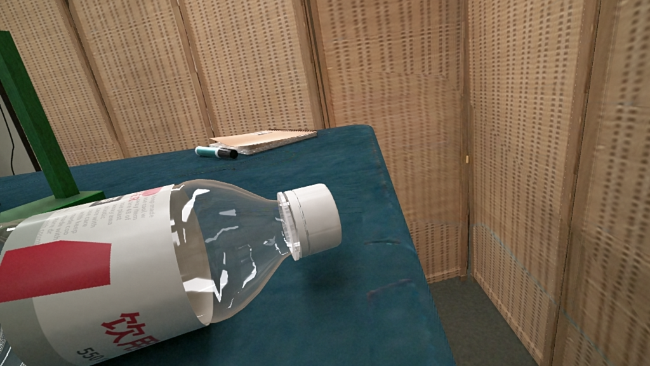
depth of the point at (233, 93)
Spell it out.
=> one thousand eighty-eight millimetres
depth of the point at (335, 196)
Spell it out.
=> two hundred sixty-three millimetres
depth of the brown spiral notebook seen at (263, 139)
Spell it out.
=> five hundred ninety-four millimetres
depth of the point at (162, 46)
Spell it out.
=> one thousand one hundred forty millimetres
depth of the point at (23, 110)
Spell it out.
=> three hundred thirty-two millimetres
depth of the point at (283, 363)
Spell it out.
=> one hundred nine millimetres
